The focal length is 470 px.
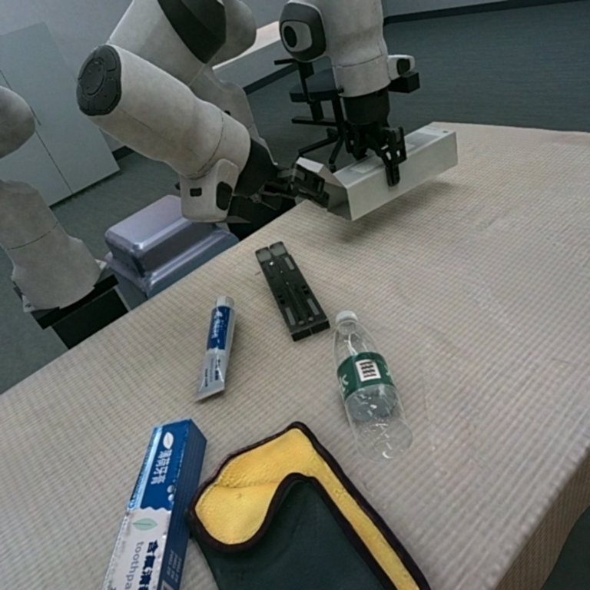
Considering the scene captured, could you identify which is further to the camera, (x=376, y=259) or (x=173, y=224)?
(x=173, y=224)

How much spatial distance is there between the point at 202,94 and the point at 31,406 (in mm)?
702

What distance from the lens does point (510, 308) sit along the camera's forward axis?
64.9 centimetres

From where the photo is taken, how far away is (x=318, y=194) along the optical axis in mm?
623

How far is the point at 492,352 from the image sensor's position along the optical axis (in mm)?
597

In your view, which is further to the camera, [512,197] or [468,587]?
[512,197]

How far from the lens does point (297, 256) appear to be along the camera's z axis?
2.938ft

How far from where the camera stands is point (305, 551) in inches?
17.36

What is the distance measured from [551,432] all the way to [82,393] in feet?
2.13

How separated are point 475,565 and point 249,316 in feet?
1.59

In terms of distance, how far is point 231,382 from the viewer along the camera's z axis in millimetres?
676

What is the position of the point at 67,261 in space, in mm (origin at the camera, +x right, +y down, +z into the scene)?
(-446, -66, 927)

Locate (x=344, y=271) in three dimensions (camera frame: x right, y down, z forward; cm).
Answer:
(8.6, -4.1, 81.9)

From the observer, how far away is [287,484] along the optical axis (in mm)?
474

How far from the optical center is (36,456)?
0.66 metres

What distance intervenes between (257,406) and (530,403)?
32.9cm

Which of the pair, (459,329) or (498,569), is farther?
(459,329)

